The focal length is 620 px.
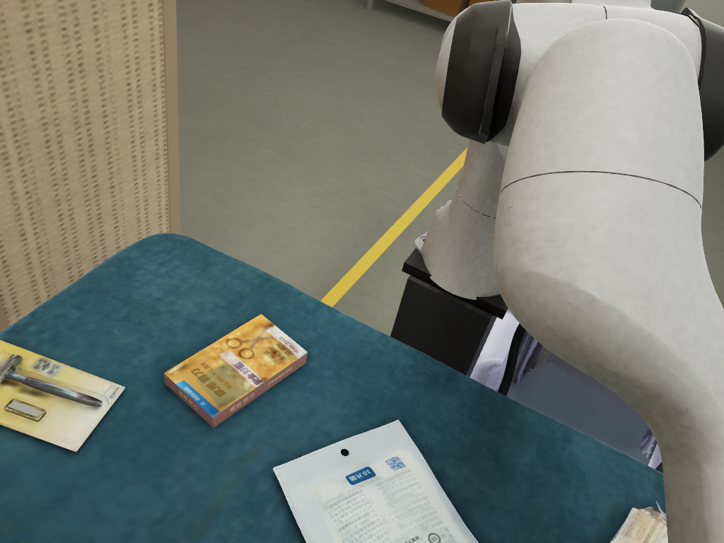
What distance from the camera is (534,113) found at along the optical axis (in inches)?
13.78

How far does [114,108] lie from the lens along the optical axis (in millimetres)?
1176

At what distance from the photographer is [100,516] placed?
0.613m

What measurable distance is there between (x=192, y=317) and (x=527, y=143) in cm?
59.1

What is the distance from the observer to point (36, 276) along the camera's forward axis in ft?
3.908

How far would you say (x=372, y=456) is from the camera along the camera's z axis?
70.1 cm

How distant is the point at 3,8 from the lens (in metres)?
0.903

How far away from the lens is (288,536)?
2.069 ft

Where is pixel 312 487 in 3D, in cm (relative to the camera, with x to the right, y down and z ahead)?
(-5.3, 22.8, 65.8)

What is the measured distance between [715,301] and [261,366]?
1.784ft

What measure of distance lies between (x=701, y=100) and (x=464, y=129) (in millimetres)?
157

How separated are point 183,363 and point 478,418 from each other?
369 mm

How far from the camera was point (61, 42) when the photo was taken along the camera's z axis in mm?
1013

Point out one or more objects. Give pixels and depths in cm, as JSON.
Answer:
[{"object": "yellow razor package", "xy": [47, 401], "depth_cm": 69.1}]

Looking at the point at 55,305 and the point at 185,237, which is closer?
the point at 55,305

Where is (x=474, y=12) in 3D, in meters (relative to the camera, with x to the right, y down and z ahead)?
(0.079, -0.183, 0.441)

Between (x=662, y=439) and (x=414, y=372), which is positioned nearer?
(x=662, y=439)

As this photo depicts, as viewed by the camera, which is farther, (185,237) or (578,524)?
(185,237)
